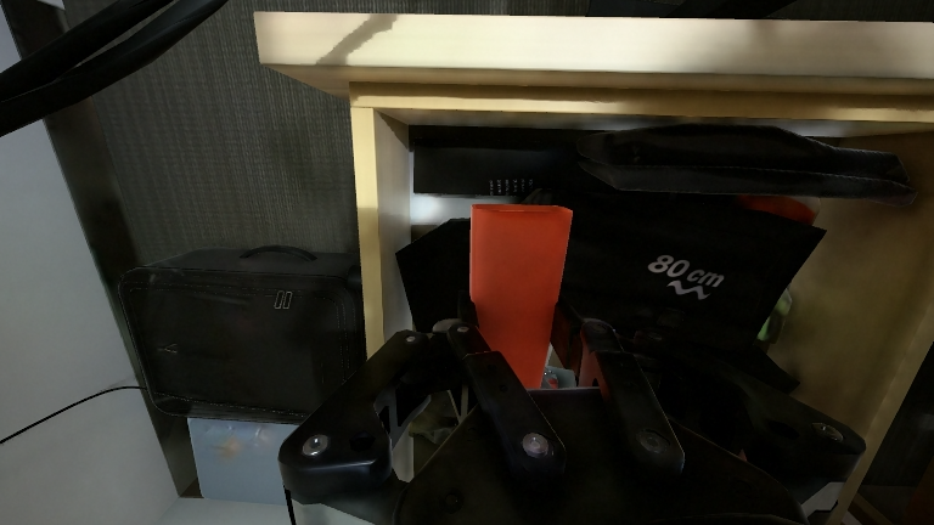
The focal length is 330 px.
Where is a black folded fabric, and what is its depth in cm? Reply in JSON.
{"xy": [775, 170], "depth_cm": 17.4}
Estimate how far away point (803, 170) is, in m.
0.175
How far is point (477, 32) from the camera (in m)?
0.131
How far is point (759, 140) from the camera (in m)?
0.167
